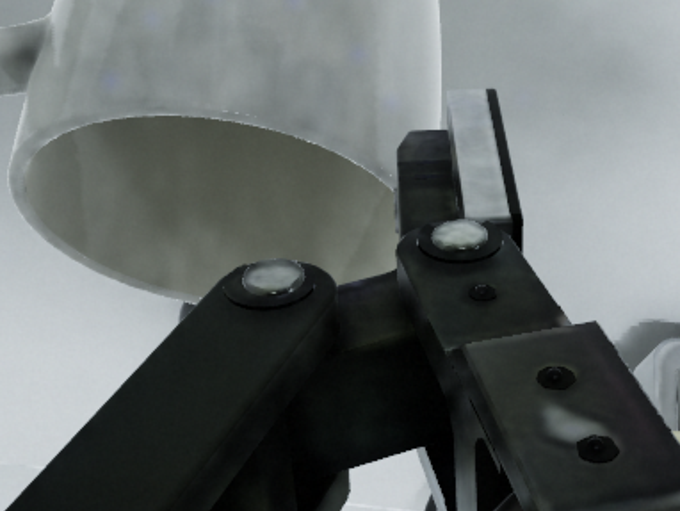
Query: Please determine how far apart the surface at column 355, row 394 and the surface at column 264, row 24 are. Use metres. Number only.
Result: 0.088
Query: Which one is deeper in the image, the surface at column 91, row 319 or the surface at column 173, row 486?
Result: surface at column 91, row 319
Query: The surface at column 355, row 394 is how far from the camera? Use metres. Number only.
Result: 0.123
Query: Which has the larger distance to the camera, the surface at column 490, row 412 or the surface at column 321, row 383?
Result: surface at column 321, row 383
